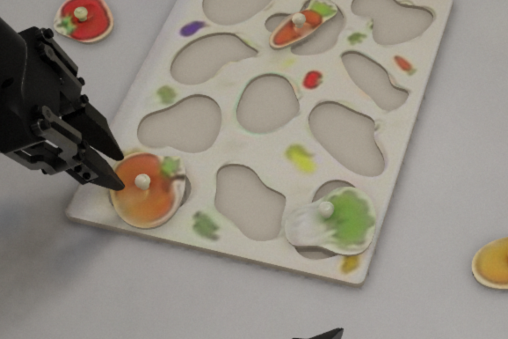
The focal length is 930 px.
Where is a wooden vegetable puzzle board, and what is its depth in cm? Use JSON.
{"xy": [226, 92], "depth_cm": 76.3}
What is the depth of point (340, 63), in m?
0.775
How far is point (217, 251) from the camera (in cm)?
68.3
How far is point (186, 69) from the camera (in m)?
0.782
